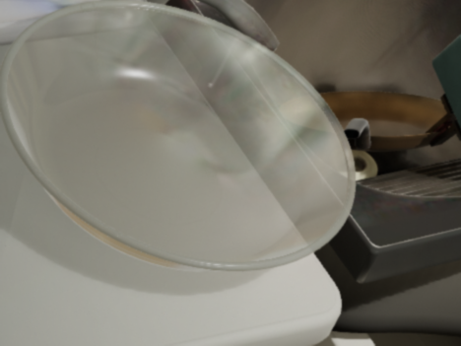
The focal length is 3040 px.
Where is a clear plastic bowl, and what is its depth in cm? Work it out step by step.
Location: (108, 79)
Opposite edges: (5, 54), (343, 223)
Span in the image = √((343 − 5)² + (223 − 54)²) = 378 px
Actual span ≈ 42.1 cm
Distance = focal length × actual span ÷ span in the image = 3040 × 42.1 ÷ 378 = 338.6 cm
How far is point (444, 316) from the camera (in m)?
3.727
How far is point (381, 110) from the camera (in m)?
3.955
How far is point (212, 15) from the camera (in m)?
3.671
